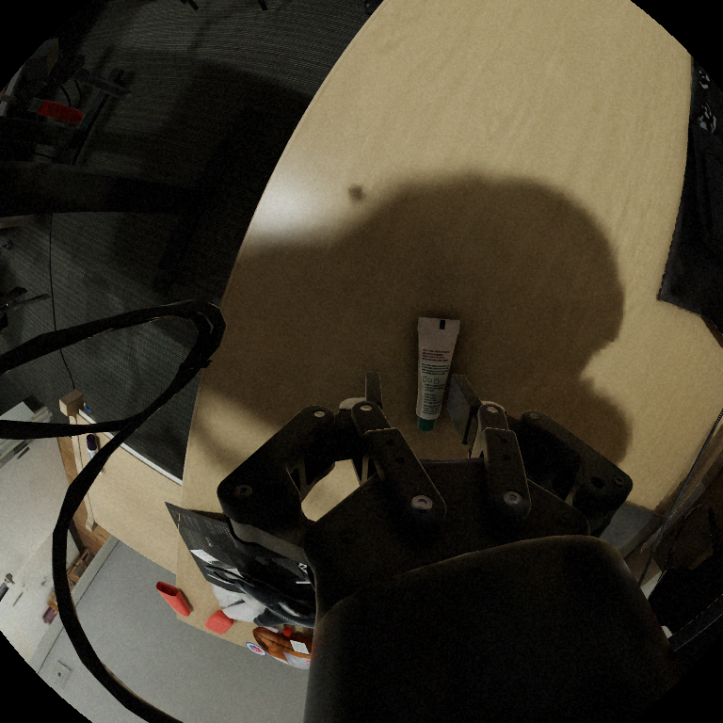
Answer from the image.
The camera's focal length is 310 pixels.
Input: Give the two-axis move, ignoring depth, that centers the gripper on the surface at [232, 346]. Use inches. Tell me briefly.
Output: 4.4 inches left and 0.7 inches up to line up with the surface at [232, 346].
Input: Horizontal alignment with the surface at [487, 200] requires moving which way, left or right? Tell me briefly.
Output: Right, I think.
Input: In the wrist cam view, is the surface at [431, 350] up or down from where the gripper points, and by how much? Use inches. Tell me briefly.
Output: Moving 0.8 inches up aligns it.
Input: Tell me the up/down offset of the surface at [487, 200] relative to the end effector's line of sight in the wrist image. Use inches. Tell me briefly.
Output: Jog 4.2 inches up.
